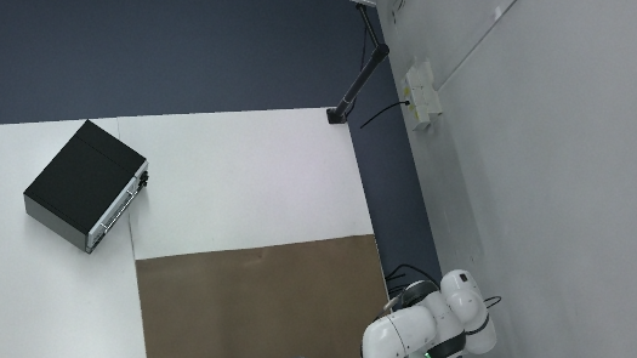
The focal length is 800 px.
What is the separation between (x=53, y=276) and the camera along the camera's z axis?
2.339 meters

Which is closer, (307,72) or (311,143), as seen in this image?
(311,143)

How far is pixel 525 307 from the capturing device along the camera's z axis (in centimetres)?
294.9

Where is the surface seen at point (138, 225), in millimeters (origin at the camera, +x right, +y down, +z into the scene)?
(-558, 143, 2467)

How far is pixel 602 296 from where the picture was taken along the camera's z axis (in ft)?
8.340

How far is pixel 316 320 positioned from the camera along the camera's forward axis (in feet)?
8.253

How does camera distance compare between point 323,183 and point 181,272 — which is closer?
point 181,272

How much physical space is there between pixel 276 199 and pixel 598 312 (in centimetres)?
109.7

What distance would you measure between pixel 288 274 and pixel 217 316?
0.868 ft

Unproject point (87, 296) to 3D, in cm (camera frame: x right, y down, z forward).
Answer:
(-68.1, 34.8, 234.5)

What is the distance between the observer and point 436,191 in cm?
354.4

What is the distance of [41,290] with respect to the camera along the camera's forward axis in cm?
231.4

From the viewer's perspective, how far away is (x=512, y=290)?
9.922 ft

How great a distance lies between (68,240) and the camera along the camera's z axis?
235.9cm

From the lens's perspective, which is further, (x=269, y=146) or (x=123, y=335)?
(x=269, y=146)

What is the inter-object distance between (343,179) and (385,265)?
0.867 metres

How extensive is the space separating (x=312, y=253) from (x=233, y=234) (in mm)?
265
